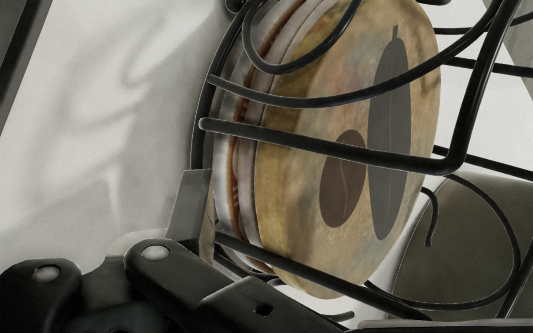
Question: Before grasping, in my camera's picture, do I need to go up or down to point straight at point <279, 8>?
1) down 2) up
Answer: 2)

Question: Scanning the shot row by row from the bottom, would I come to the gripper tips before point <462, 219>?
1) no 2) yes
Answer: 1)

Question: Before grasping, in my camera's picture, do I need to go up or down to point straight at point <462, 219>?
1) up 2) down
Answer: 2)

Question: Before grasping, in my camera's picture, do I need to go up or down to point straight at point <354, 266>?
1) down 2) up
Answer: 1)

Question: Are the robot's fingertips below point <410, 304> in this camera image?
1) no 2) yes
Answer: 1)

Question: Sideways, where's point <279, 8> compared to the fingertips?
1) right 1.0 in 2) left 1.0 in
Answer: 2)

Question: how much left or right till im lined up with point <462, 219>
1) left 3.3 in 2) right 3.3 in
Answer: 2)

